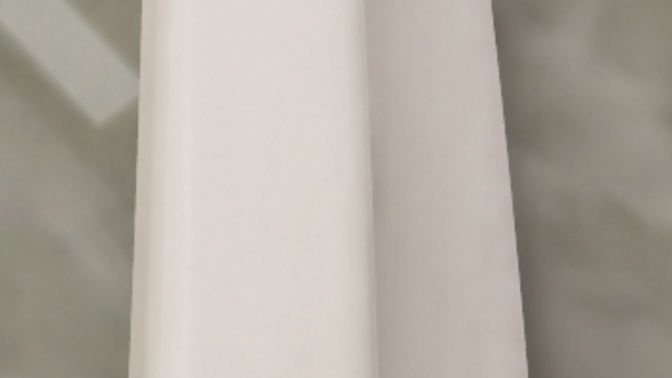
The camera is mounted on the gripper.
Estimate depth: the spot at pixel column 25, row 256.
0.175 m
Estimate the camera's range to the spot at pixel column 383, row 212.
0.161 m
Depth-wise, the spot at pixel column 79, row 108 or the spot at pixel column 235, row 246: which comes first?
the spot at pixel column 235, row 246
In terms of distance from the camera, does the spot at pixel column 225, row 89 exceed the spot at pixel column 409, row 70?
no
How far is the spot at pixel column 592, row 133 from where the picture was taken?
0.202 m
How far is the spot at pixel column 25, row 256 away from the spot at pixel column 225, row 89?
0.084 m
